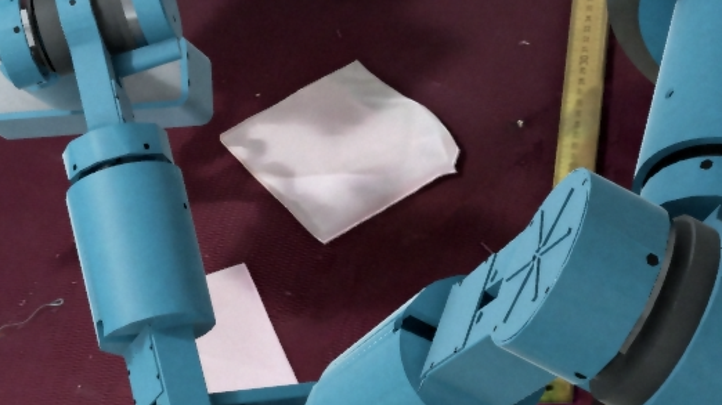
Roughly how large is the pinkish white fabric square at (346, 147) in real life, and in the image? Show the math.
True size ~ 12.5 cm
Edge pixels: (269, 190), (423, 105)
Size in pixels = sqrt((423 - 269)**2 + (190 - 105)**2) = 176 px
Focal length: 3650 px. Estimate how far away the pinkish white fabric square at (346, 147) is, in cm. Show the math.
Distance = focal length * true size / size in pixels = 3650 * 12.5 / 176 = 259.2 cm
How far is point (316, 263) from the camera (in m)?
2.47
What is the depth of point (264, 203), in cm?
251.4
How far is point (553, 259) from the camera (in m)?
1.69
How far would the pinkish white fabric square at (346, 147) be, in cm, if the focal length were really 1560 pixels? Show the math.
Distance = focal length * true size / size in pixels = 1560 * 12.5 / 176 = 110.8 cm
